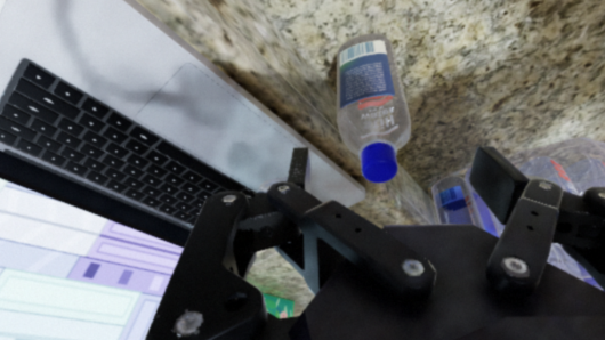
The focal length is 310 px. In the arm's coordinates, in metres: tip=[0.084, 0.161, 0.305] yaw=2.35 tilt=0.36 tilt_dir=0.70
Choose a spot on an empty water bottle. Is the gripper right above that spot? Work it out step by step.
Empty water bottle: pixel (361, 100)
Where the gripper would land: (364, 1)
Offset right in the image: about -0.007 m
Offset up in the image: about -0.033 m
Image right, in the arm's axes = (cos(yaw), sin(yaw)) = (cos(2.35), sin(2.35)) = (-0.703, 0.711)
Image up, in the arm's axes = (-sin(yaw), cos(yaw)) = (-0.711, -0.703)
Move = offset right * image right + offset up * image up = -0.007 * (-0.703, 0.711) + (-0.033) * (-0.711, -0.703) = (0.028, 0.018) m
Target = tip + move = (0.084, 0.161) + (0.028, 0.018) = (0.112, 0.179) m
Distance to move = sqrt(0.028^2 + 0.018^2) = 0.033 m
Lined up (within 0.02 m)? 0.033 >= 0.02, so no
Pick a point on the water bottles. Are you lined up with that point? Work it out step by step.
Water bottles: pixel (450, 195)
Where the gripper would land: (364, 1)
Offset right in the image: about 0.162 m
Offset up in the image: about -0.275 m
Image right, in the arm's axes = (cos(yaw), sin(yaw)) = (cos(2.35), sin(2.35)) = (-0.703, 0.711)
Image up, in the arm's axes = (-sin(yaw), cos(yaw)) = (-0.711, -0.703)
Move = offset right * image right + offset up * image up = 0.162 * (-0.703, 0.711) + (-0.275) * (-0.711, -0.703) = (0.082, 0.309) m
Target = tip + move = (0.084, 0.161) + (0.082, 0.309) = (0.166, 0.470) m
Distance to move = sqrt(0.082^2 + 0.309^2) = 0.320 m
Lined up (within 0.02 m)? 0.320 >= 0.02, so no
